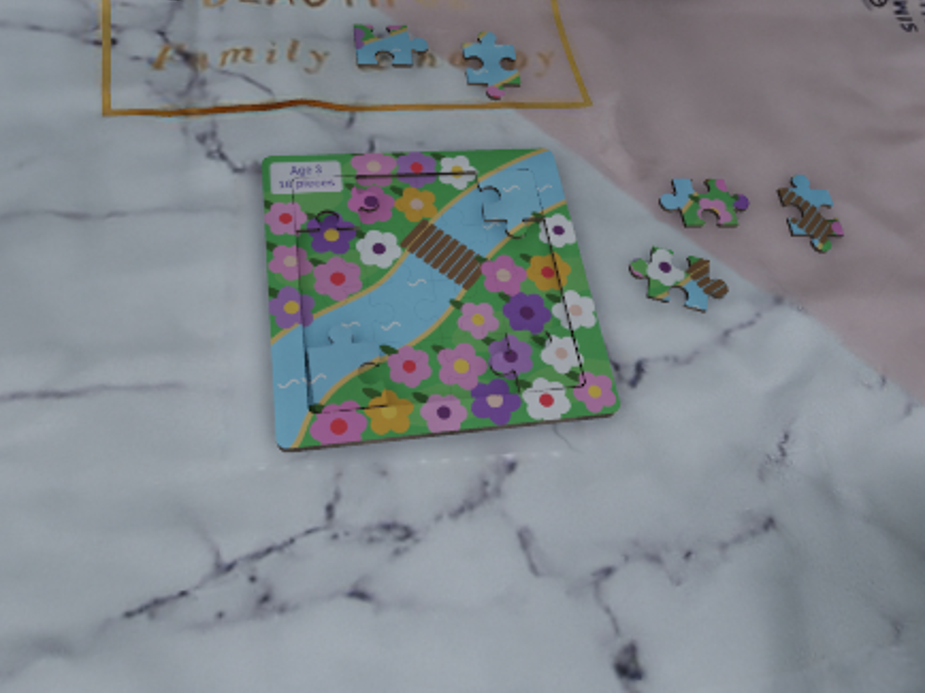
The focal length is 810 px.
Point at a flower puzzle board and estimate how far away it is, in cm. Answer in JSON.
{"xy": [410, 286], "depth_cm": 37.3}
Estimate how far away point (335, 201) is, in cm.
38.6
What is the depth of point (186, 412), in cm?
33.0
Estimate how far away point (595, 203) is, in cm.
42.1
